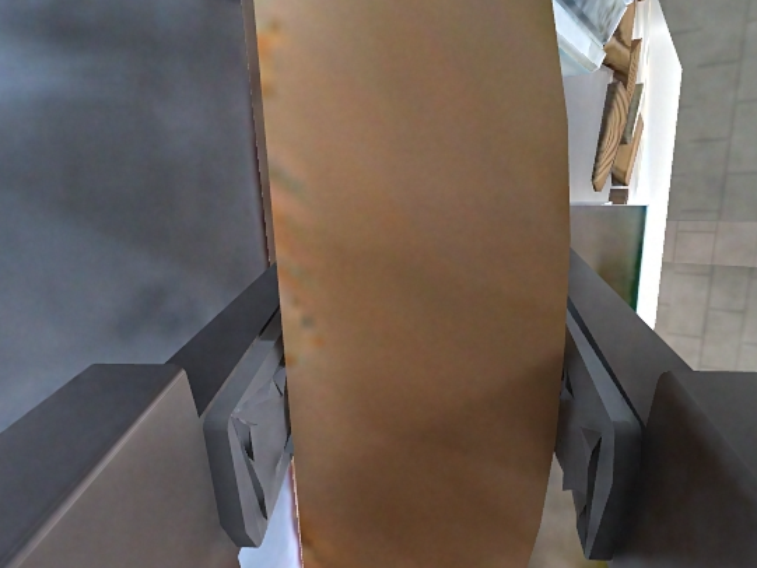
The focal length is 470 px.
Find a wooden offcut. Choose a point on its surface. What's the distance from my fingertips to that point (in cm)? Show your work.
Where the fingertips would meet: pixel (428, 296), depth: about 7.3 cm
Wooden offcut: pixel (610, 109), depth: about 50.1 cm
Ahead = object depth - fingertip depth = 50.1 - 7.3 = 42.8 cm
Right of the fingertips: about 21.2 cm
Down from the fingertips: about -20.8 cm
Distance = sqrt(ahead^2 + right^2 + down^2) = sqrt(42.8^2 + 21.2^2 + (-20.8)^2) = 52.1 cm
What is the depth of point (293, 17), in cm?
3.9
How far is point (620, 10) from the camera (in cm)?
21.3
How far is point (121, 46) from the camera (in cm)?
10.0
